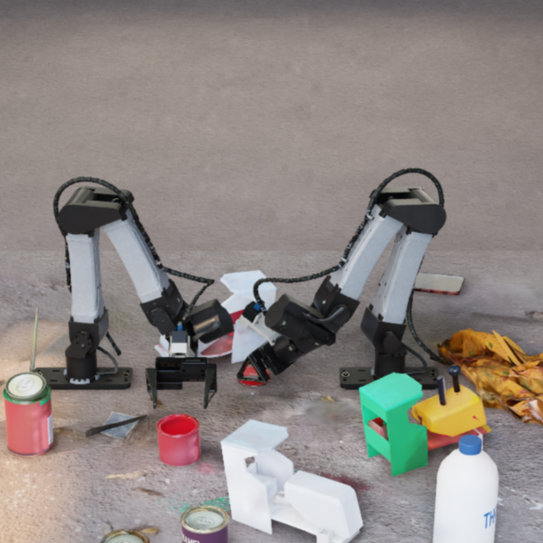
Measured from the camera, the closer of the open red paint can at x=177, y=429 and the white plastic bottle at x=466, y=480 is the white plastic bottle.
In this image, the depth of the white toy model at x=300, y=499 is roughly 3.00 m.
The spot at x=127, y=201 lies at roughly 3.33 m from the camera.
